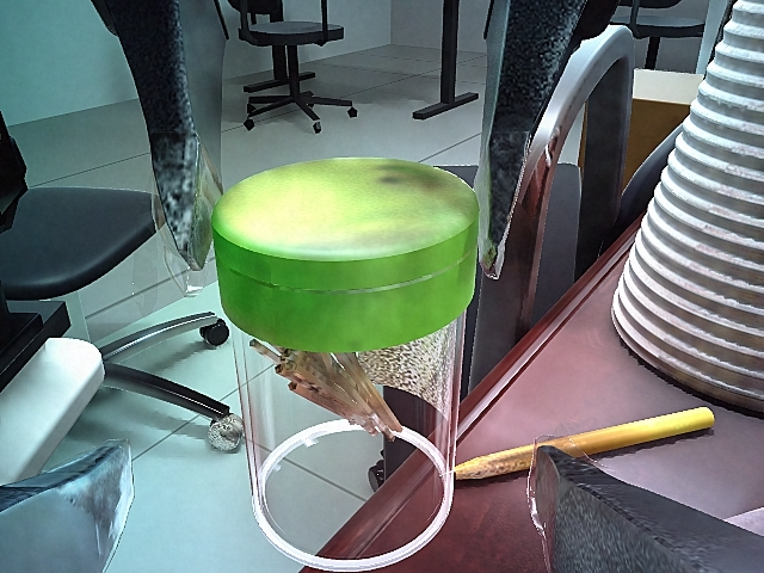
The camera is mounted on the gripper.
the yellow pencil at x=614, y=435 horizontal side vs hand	Right.
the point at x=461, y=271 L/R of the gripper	Right.
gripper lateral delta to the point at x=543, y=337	Right 101 mm.
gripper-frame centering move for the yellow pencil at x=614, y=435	Right 111 mm, then down 69 mm.
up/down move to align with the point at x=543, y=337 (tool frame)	Down 52 mm.
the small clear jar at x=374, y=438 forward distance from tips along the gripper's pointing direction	7 mm.
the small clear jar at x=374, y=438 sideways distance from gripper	Right 7 mm.
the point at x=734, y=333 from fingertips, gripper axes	Right 174 mm, then down 31 mm, then forward 196 mm.
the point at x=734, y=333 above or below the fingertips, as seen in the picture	Above.
